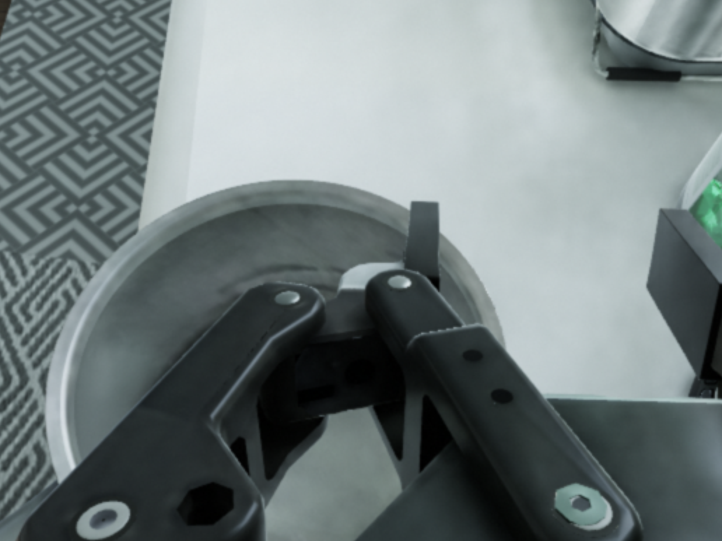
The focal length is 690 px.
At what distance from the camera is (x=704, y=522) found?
75 millimetres

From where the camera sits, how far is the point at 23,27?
5.575ft

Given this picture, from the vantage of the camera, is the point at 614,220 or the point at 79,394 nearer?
the point at 79,394

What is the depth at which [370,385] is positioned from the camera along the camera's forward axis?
12.2cm

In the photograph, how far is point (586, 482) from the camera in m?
0.073

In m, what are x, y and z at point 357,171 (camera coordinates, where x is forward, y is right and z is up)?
(0.396, 0.000, 0.058)

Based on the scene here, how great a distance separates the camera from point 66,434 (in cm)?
23.5

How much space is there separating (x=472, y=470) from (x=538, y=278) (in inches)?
11.56

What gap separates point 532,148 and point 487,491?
1.178 ft

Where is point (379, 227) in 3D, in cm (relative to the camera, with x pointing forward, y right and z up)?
(29.1, 0.9, 1.9)

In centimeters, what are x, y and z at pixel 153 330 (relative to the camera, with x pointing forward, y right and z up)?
(30.2, -8.4, -2.4)

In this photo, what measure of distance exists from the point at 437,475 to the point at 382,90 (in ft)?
1.221

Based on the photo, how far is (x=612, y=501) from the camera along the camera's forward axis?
0.231 ft

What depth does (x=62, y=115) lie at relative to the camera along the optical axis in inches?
61.81

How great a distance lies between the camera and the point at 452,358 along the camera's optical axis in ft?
0.304

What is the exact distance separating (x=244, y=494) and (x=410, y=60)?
0.402 meters

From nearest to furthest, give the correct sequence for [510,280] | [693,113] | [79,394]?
1. [79,394]
2. [510,280]
3. [693,113]

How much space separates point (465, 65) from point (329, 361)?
36.8 centimetres

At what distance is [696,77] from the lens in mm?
444

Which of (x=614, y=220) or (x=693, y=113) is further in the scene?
(x=693, y=113)

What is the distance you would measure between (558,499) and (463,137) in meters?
0.361

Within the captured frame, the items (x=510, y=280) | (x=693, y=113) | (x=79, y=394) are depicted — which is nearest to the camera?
(x=79, y=394)
